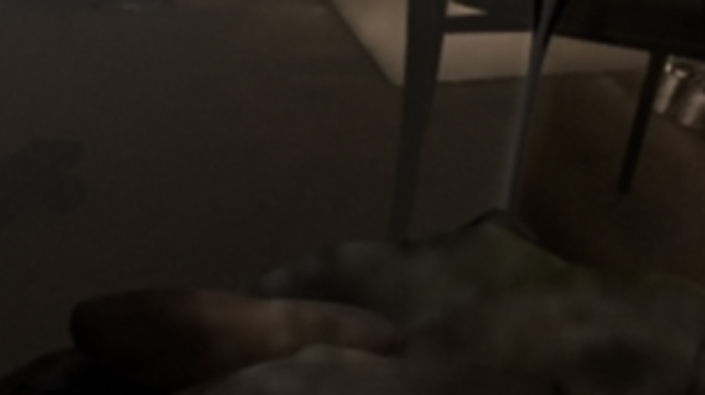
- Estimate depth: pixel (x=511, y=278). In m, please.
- about 0.317 meters
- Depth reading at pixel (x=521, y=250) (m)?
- about 0.340 meters
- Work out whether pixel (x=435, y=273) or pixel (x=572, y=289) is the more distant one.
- pixel (x=435, y=273)
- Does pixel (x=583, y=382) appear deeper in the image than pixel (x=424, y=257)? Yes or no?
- no
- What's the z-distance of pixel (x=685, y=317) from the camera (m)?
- about 0.191 meters
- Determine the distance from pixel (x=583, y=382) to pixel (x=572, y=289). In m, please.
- about 0.078 meters
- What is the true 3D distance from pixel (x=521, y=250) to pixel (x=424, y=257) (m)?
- about 0.069 meters
